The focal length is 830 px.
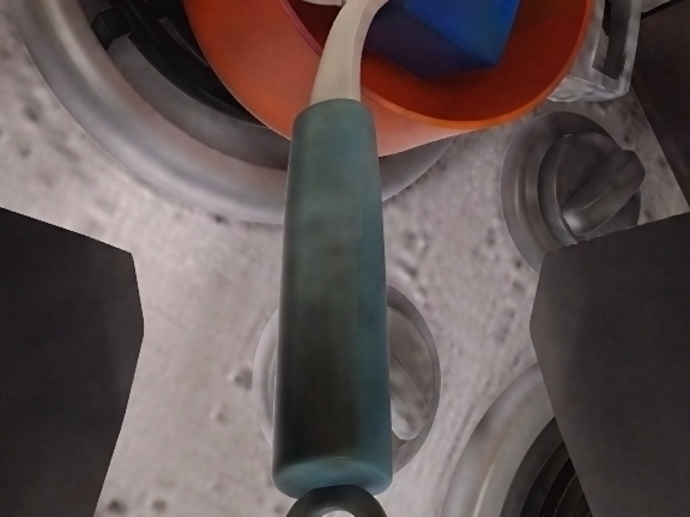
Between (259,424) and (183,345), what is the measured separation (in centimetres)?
2.7

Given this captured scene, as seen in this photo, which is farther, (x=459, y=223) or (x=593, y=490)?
(x=459, y=223)

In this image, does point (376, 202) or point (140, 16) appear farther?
point (140, 16)

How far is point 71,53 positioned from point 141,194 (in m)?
0.035

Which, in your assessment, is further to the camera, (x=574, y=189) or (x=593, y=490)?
(x=574, y=189)

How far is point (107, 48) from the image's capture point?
0.183m

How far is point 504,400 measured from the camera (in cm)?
23.7

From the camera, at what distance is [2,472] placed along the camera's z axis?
0.185 feet

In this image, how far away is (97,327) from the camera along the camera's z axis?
7.7 centimetres

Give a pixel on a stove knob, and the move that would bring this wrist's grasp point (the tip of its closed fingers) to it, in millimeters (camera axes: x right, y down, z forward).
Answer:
[569,202], offset (66, -19, 149)

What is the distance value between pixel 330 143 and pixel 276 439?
1.71 inches

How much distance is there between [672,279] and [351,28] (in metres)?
0.093

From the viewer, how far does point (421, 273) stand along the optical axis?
231 mm

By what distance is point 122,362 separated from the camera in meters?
0.086

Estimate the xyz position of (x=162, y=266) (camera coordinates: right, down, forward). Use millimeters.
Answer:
(-43, 2, 193)

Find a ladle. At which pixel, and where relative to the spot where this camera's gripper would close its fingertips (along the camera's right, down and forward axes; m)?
(331, 442), offset (-0.001, 0.017, -0.005)

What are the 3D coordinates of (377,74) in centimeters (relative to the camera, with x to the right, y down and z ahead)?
(0.8, -4.5, 20.4)

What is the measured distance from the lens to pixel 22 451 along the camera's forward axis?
0.060m

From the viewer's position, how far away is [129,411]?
186 millimetres
